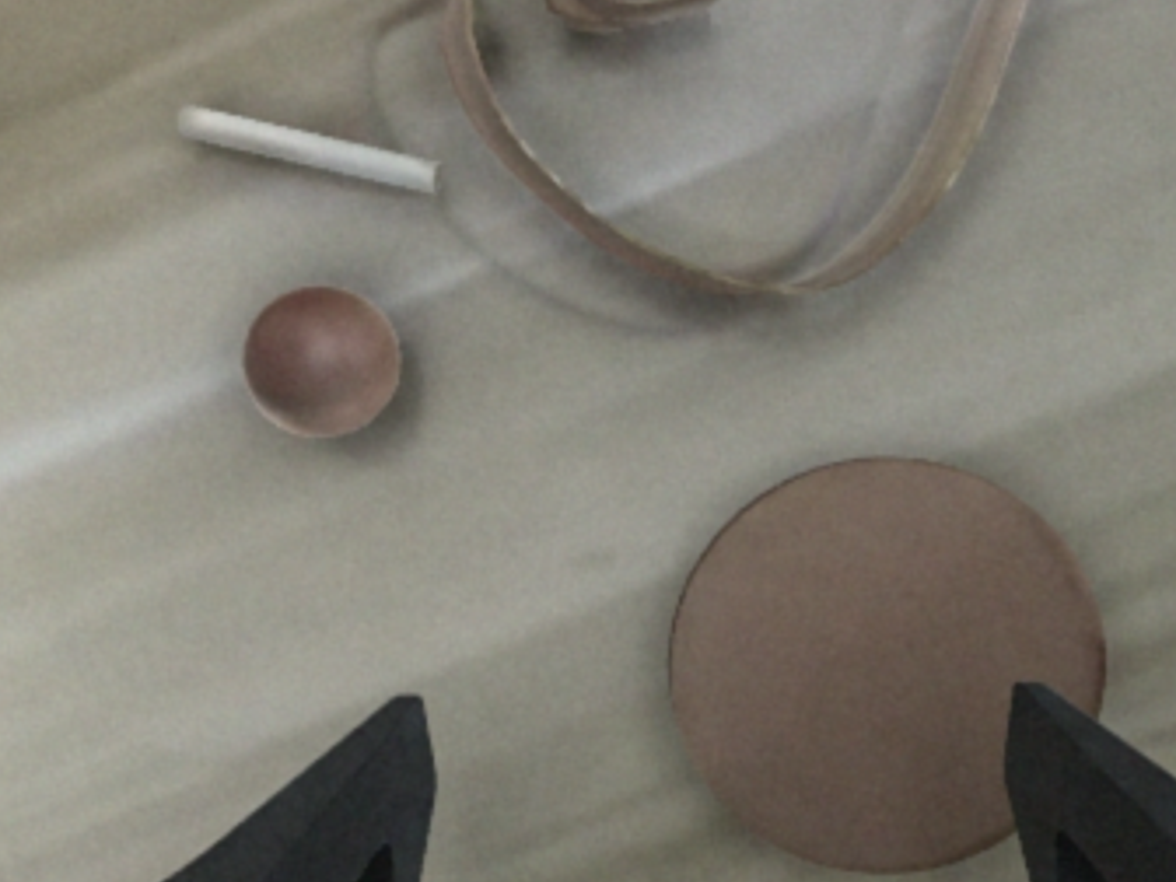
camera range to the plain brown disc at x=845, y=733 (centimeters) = 16
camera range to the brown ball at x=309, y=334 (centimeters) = 13
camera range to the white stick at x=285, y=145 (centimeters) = 14
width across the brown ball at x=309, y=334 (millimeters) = 23
